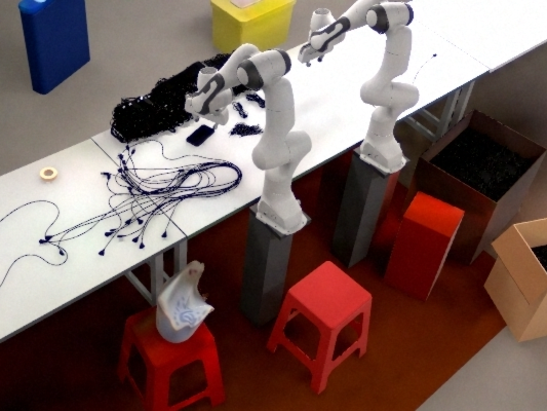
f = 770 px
> Give the depth of the carton near x=428, y=218 relative to the camera. Answer in a sentence.
Looking through the camera, the carton near x=428, y=218 is about 3.61 meters away.
> When you look at this photo, can you tell me which of the two, the spot at pixel x=184, y=133 or the red stool near x=150, y=346, is positioned farther away from the camera that took it? Answer in a sentence.
From the camera's viewpoint, the farther of the spot at pixel x=184, y=133 and the red stool near x=150, y=346 is the spot at pixel x=184, y=133.
> Verify: the black smartphone near x=197, y=136 has smaller depth from the camera than the white sack near x=178, y=327. (Y/N)
N
> Depth ordering question: the spot at pixel x=296, y=52 in front of the spot at pixel x=286, y=84 relative to the camera? (Y/N)
N
> Of the two, the spot at pixel x=441, y=167 and the spot at pixel x=5, y=375, which one is farther back? Answer in a sentence.
Between the spot at pixel x=441, y=167 and the spot at pixel x=5, y=375, the greater distance from the camera belongs to the spot at pixel x=441, y=167.
> Can you tell me which is farther away, the spot at pixel x=63, y=65 or the spot at pixel x=279, y=374? Answer in a sentence.
Of the two, the spot at pixel x=63, y=65 and the spot at pixel x=279, y=374, the farther is the spot at pixel x=63, y=65.
